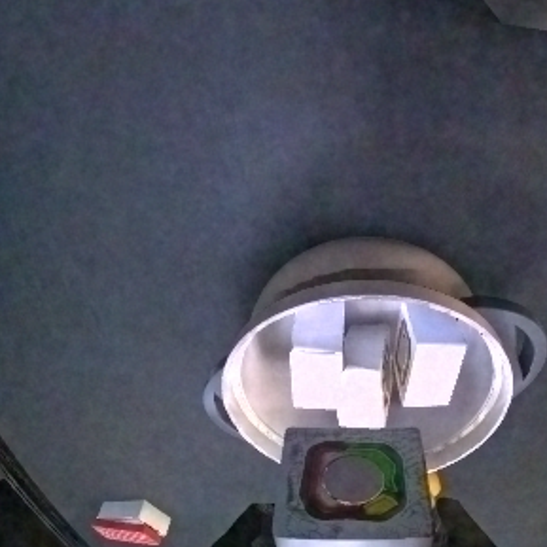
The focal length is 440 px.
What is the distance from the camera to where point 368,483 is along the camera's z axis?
0.105 metres

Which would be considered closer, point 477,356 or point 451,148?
point 451,148

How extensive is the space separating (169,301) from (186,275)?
0.022 metres

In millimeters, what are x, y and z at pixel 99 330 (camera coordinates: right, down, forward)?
(-107, 37, 259)

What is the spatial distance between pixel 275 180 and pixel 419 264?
2.74 inches

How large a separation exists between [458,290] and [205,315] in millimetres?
130

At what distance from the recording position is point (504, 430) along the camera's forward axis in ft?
0.837

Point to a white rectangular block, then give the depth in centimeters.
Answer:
[345, 502], 10.1 centimeters

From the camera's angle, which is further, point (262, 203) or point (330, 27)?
point (262, 203)

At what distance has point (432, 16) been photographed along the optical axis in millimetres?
137

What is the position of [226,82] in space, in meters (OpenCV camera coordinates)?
(-0.021, -0.076, 0.167)

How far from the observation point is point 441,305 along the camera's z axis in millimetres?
137

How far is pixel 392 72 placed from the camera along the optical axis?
6.00 inches

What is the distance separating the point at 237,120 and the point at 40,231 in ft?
0.443

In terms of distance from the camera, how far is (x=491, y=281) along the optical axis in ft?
0.639

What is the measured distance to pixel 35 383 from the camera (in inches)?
12.26

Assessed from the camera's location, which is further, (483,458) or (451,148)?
(483,458)

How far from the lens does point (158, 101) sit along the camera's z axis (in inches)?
6.93
